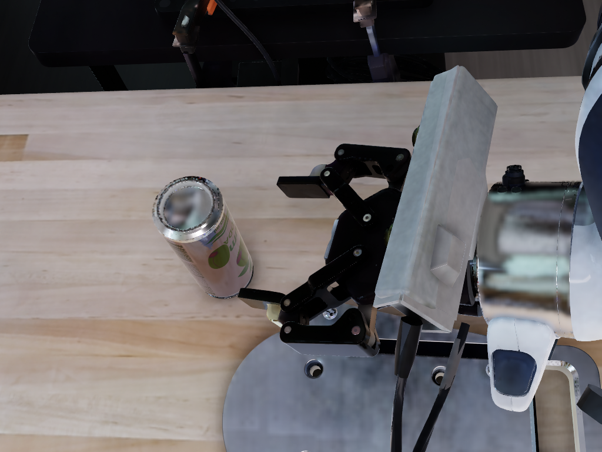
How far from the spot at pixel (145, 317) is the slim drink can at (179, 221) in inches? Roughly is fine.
6 in.
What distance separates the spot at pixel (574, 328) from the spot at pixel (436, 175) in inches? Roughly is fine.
4 in.
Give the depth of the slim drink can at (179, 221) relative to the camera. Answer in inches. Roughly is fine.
17 in.
